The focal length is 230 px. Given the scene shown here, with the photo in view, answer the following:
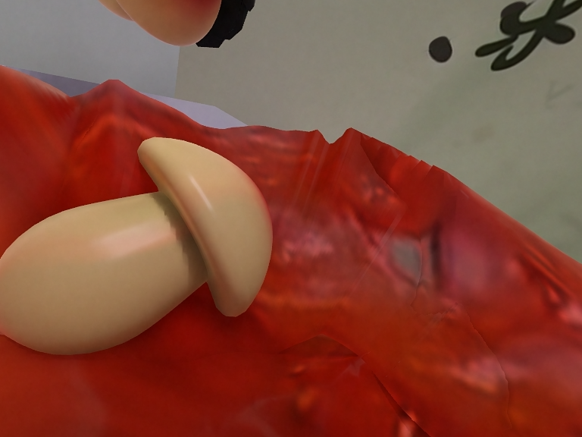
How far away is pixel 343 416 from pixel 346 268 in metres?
0.048

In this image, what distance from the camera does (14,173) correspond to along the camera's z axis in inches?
2.39

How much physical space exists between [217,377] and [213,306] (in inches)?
0.91

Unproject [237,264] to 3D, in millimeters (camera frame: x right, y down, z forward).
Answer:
(-14, 12, 62)

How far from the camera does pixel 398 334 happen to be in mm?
88

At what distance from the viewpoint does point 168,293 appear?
0.067 meters

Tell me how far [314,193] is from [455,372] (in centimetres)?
8.6

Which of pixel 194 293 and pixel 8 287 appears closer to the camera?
pixel 8 287

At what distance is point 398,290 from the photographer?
93 millimetres

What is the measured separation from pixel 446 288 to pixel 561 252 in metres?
0.047

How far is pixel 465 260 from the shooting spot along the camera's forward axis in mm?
88

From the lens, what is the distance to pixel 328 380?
80mm

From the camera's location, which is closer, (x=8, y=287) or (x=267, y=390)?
(x=8, y=287)

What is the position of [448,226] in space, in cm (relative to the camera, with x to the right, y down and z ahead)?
(6.0, 0.3, 8.9)

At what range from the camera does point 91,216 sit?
0.060 m

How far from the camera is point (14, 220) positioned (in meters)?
0.062
